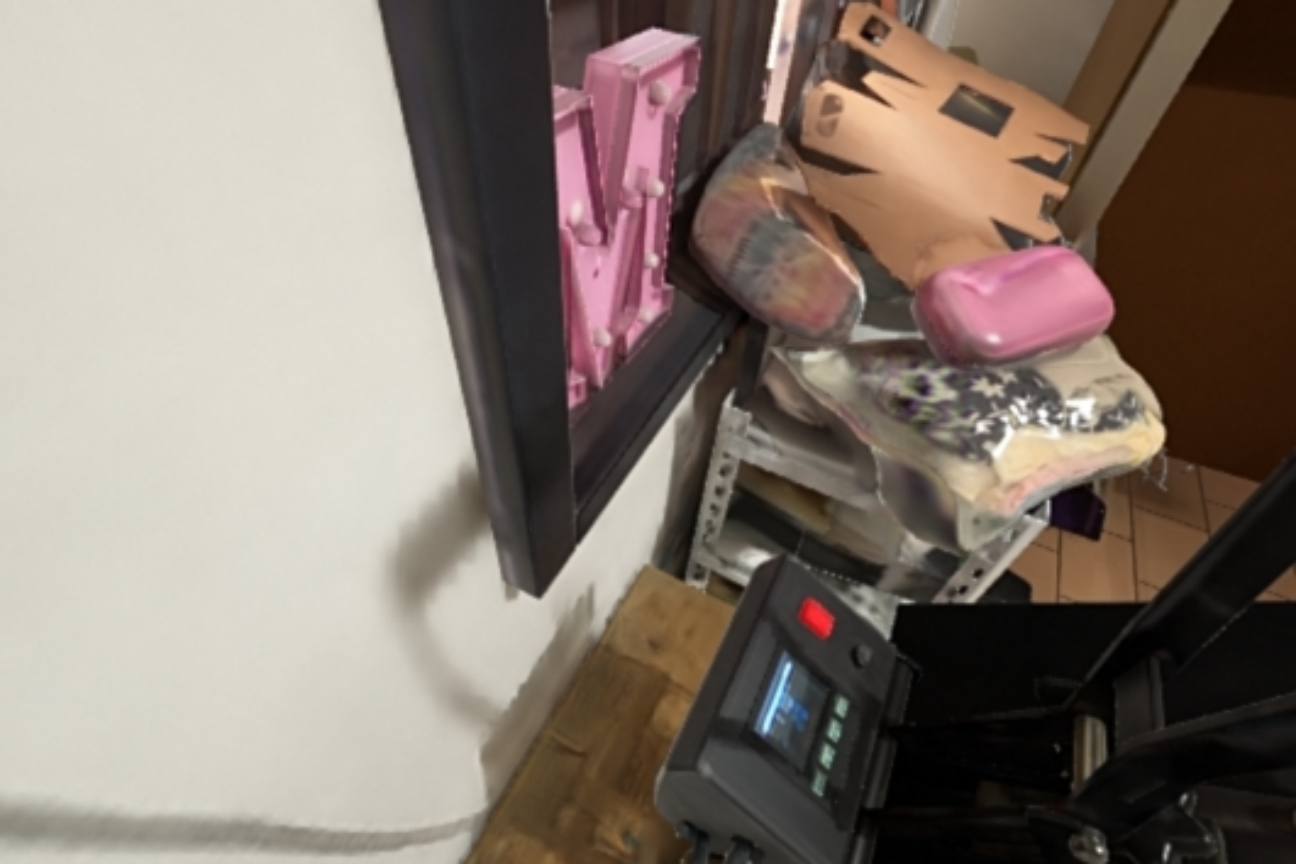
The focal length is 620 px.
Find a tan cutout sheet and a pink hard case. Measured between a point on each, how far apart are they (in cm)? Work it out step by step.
Tan cutout sheet: at (904, 220), depth ≈ 55.3 cm
Pink hard case: at (1033, 308), depth ≈ 48.1 cm
Gap across the image ≈ 11.5 cm
Depth gap = 55.3 - 48.1 = 7.2 cm
Distance = sqrt(gap across the image^2 + depth gap^2) = sqrt(11.5^2 + 7.2^2) = 13.6 cm
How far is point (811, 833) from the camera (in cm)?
33.1
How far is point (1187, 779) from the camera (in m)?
0.212
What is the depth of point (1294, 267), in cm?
151.5
